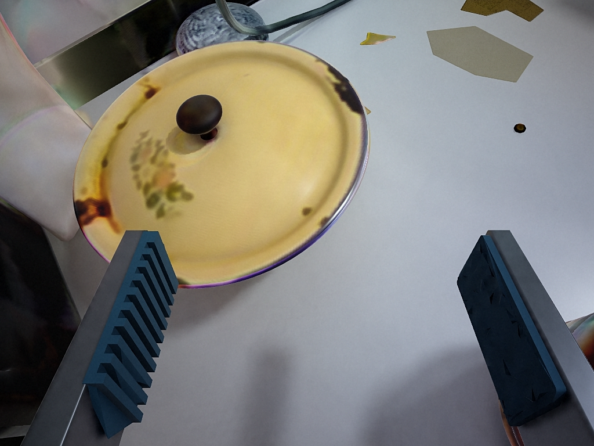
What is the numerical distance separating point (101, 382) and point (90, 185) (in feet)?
0.488

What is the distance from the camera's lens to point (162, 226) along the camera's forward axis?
6.71 inches

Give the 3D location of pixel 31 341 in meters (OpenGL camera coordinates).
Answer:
(-0.131, -0.058, -0.180)

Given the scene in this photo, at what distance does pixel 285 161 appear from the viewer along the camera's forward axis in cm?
17.2

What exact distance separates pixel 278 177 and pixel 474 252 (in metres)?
0.093

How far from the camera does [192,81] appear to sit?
8.26 inches

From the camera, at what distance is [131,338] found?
8.3 cm

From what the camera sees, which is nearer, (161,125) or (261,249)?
(261,249)

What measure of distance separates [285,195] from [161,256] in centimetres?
7.7

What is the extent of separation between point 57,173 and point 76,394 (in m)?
0.234

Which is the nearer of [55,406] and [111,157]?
[55,406]

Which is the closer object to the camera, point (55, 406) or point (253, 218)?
point (55, 406)

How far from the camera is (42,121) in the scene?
243mm

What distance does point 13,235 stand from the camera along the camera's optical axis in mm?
226

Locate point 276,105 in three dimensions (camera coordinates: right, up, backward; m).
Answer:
(-0.010, 0.059, -0.186)

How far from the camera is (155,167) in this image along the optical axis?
180mm

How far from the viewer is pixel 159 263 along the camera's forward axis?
102 millimetres
